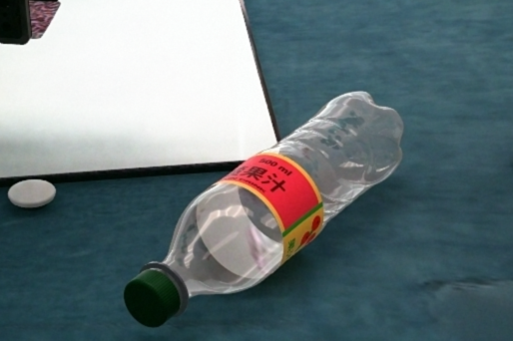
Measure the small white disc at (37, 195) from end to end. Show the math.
Physical span ≈ 3.0 cm
Endpoints: (7, 195), (54, 195)
Apparent span = 54 - 7 = 47 px
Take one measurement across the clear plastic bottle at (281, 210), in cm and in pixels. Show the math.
Physical span ≈ 6.1 cm
Endpoints: (244, 162), (307, 244)
Apparent span = √((307 - 244)² + (244 - 162)²) = 103 px
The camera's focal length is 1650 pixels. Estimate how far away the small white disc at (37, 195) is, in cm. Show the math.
Depth = focal length · physical span / apparent span = 1650 · 3.0 / 47 = 105.3 cm
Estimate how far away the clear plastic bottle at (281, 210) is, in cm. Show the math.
Depth = focal length · physical span / apparent span = 1650 · 6.1 / 103 = 97.7 cm
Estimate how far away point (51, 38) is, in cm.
125.8
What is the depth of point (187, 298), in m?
0.90
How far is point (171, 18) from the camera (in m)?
1.29
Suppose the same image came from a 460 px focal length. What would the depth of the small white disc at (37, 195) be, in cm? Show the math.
Depth = focal length · physical span / apparent span = 460 · 3.0 / 47 = 29.4 cm
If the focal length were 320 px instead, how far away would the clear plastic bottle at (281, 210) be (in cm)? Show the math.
Depth = focal length · physical span / apparent span = 320 · 6.1 / 103 = 19.0 cm
